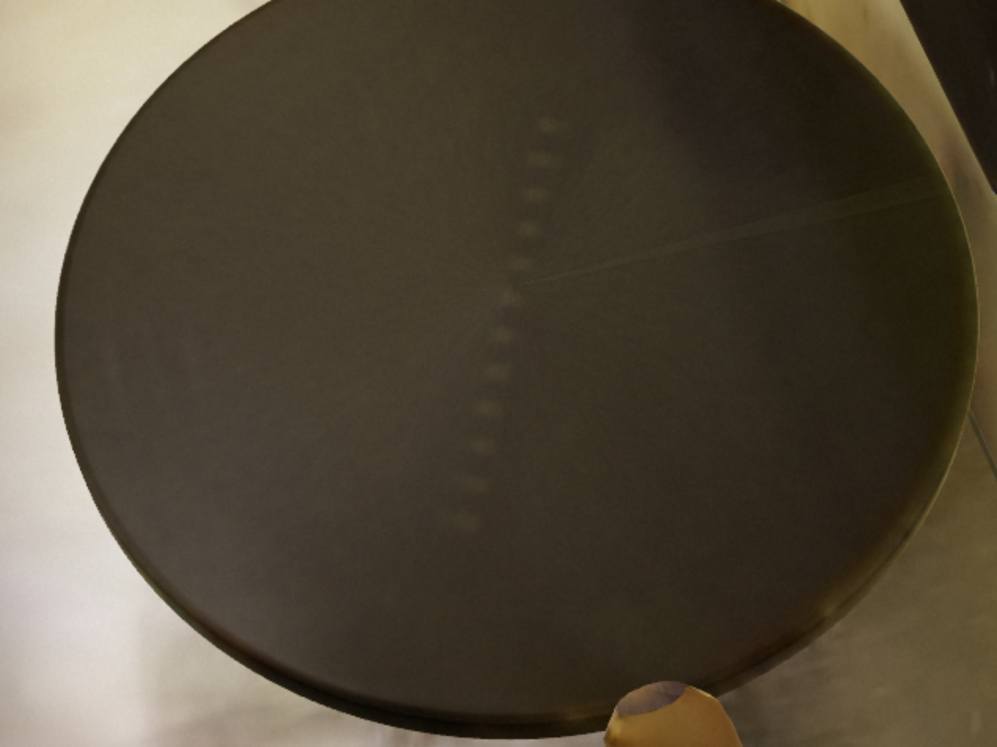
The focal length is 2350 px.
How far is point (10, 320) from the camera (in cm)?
92.0
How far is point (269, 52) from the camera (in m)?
0.821
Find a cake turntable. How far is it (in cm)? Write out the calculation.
Position in the image: (558, 314)
Opposite edges: (78, 467), (955, 204)
Size in the image = √((955 − 78)² + (467 − 204)²) = 916 px
True size ≈ 29.6 cm
Distance from the camera = focal length × true size ÷ size in the image = 2350 × 29.6 ÷ 916 = 75.9 cm
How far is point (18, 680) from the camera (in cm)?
83.7
